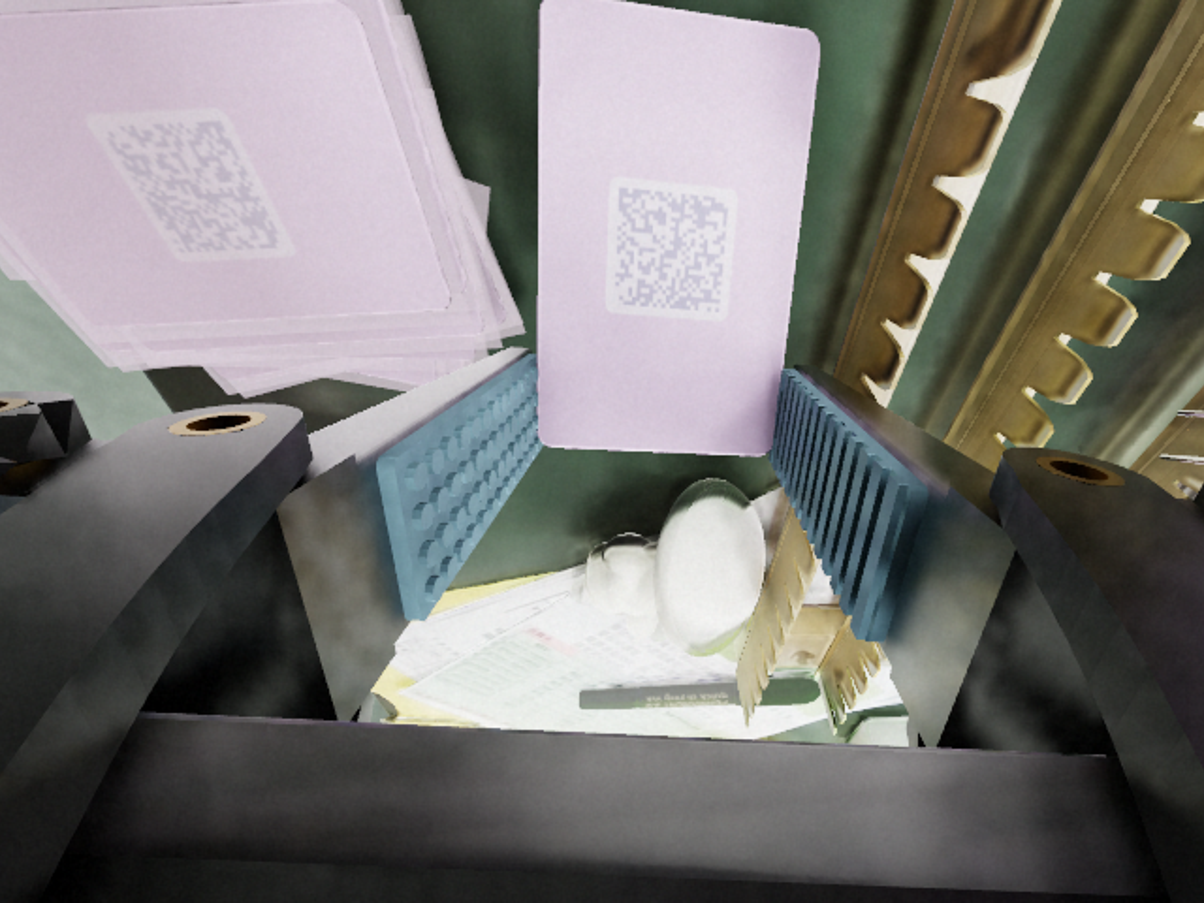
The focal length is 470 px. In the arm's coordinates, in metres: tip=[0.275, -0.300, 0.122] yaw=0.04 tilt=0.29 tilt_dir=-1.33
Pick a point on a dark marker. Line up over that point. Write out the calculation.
Dark marker: at (642, 698)
Where the gripper would land: (657, 332)
Offset right in the image ≈ 0.001 m
Offset up in the image ≈ -0.217 m
Image right, in the arm's axes = (cos(yaw), sin(yaw)) = (cos(0.04), sin(0.04)) = (0.999, 0.040)
Image up, in the arm's axes = (-sin(yaw), cos(yaw)) = (-0.040, 0.999)
Move = offset right × image right + offset up × image up = 0.001 × (0.999, 0.040) + (-0.217) × (-0.040, 0.999) = (0.010, -0.217) m
Target = tip + move = (0.275, -0.300) + (0.010, -0.217) = (0.285, -0.517) m
Distance to move = √(0.010² + (-0.217)²) = 0.217 m
Lined up already (within 0.02 m)? 0.217 ≥ 0.02, so no
